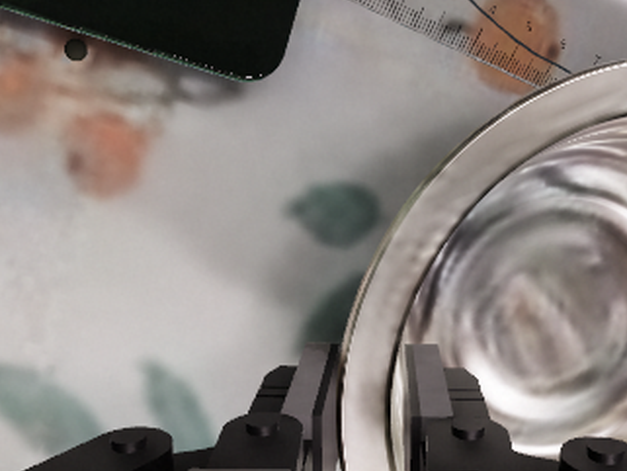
Relative to the camera, point [133, 147] sits at a depth of 17.6 centimeters.
The distance between the lens and point [122, 434] is 11.2 centimeters.
The camera is separated from point [10, 393] by 18.2 centimeters.
Of the pair point [543, 462] and point [225, 346], the one farther out is point [225, 346].
distance from point [262, 4] to point [225, 346] is roughly 7.9 centimeters
